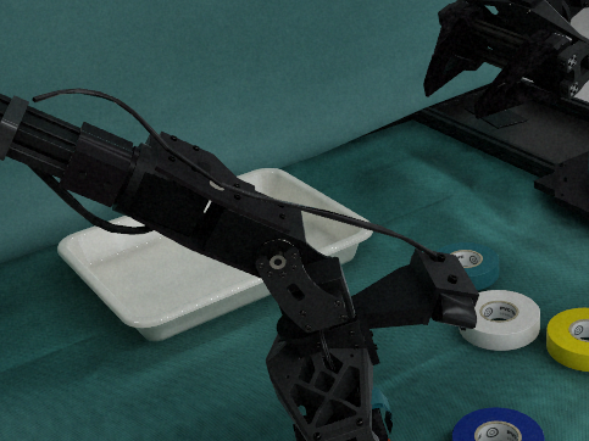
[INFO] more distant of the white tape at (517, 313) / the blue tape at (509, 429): white tape
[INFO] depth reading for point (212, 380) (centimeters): 91
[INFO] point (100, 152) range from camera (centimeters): 59
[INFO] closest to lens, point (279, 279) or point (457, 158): point (279, 279)
